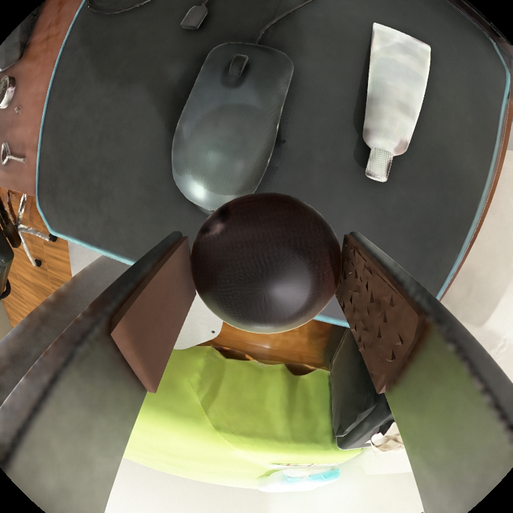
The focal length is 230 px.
Input: How much reach is still needed along the approach axis to get level with the grey mouse at <218, 174>? No need to be exact.
Output: 6 cm
Input: Does the end effector need a leftward or rightward shift to align with the white tube at <400, 63>?
Output: Right
Input: Before grasping the grey mouse at <218, 174>, what lateral and vertical alignment move is needed? No need to be exact.
Output: 3 cm left, 3 cm up
Input: How much reach is still needed along the approach axis to get level with the white tube at <400, 63>? No need to be exact.
Output: 7 cm
